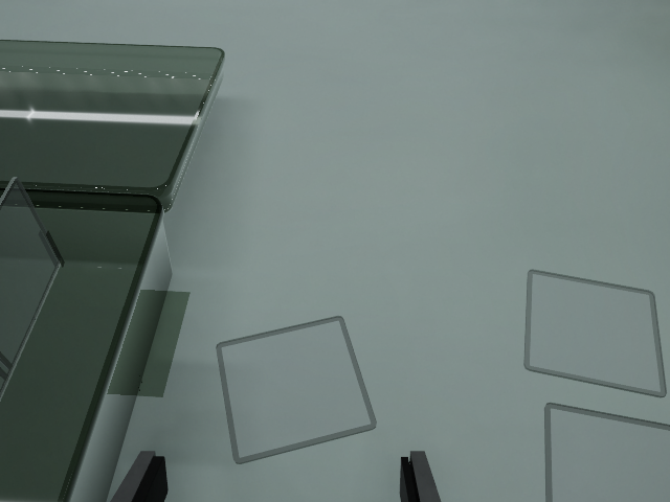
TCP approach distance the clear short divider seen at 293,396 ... 48 mm.
